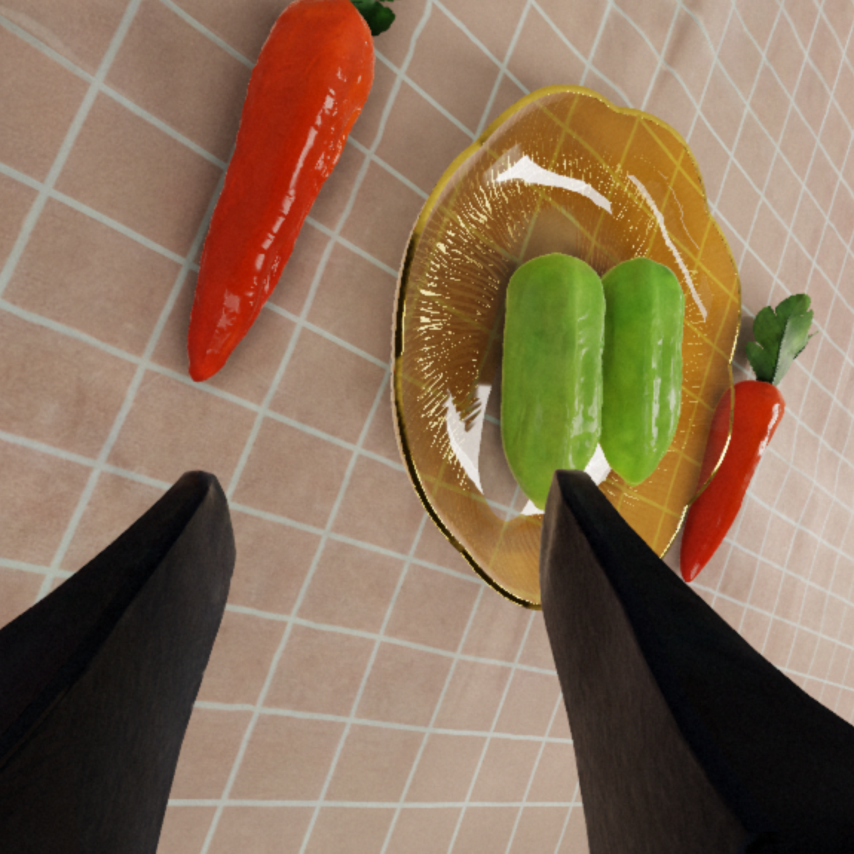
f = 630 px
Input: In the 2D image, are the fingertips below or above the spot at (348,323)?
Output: below
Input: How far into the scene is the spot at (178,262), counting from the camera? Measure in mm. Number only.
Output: 227
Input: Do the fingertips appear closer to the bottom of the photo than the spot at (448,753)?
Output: no
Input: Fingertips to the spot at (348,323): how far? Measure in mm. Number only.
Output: 164
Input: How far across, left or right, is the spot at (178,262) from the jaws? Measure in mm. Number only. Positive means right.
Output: -83
